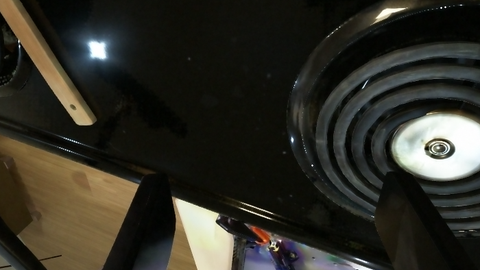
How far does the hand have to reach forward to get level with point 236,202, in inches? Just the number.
5.2
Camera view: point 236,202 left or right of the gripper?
left
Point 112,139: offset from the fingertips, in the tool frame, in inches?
5.9 to the left, 4.5 down and 7.0 forward
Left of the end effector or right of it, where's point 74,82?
left
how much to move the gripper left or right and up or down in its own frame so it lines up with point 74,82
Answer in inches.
6.8 to the left and 2.0 down
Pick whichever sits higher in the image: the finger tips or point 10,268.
the finger tips
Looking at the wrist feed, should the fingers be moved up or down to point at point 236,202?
down
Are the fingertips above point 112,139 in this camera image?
no
